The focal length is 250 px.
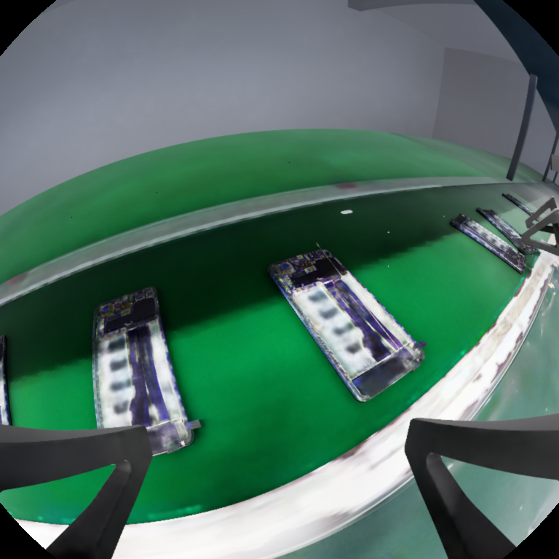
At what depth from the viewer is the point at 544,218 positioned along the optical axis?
191mm

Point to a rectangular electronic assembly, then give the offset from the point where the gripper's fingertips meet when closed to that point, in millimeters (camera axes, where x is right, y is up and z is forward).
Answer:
[129, 357], offset (-126, -11, 110)

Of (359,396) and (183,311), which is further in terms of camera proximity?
(183,311)

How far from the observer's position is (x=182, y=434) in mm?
135

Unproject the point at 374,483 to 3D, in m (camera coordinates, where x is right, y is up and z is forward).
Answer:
(0.060, -0.130, 0.110)

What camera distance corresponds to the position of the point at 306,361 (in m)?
0.185

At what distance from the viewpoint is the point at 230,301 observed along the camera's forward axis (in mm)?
230

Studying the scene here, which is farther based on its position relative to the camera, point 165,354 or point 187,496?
point 165,354

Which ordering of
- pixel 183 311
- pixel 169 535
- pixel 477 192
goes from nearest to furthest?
pixel 169 535, pixel 183 311, pixel 477 192

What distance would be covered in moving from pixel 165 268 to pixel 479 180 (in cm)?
97.3

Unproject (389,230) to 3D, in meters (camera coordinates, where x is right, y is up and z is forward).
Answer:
(0.159, 0.071, 0.329)

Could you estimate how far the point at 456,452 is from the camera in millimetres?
40

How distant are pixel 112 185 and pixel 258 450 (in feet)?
2.147

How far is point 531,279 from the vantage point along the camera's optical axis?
249 millimetres

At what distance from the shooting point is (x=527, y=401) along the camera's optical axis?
0.128m

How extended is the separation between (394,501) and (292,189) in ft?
1.452

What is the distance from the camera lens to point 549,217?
0.588ft

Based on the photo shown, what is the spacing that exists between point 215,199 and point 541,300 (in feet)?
1.820
